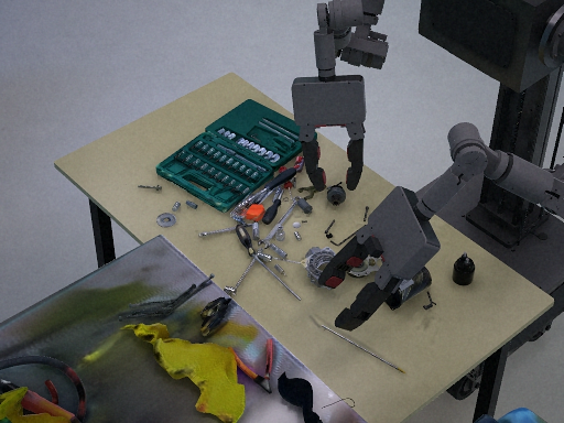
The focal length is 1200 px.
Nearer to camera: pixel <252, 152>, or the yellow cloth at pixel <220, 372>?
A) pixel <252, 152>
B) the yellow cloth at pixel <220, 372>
B
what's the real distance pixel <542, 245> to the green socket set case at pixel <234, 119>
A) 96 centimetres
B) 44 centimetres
A
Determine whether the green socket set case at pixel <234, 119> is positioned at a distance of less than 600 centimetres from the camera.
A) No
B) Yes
B
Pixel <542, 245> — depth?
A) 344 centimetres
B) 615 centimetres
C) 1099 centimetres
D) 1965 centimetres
A
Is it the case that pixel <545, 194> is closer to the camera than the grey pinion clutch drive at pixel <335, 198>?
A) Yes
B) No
A
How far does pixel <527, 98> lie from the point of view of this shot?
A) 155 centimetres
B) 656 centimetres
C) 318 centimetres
C
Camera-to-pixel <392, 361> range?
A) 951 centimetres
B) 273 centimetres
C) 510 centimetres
B
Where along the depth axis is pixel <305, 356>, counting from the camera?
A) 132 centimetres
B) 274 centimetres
B
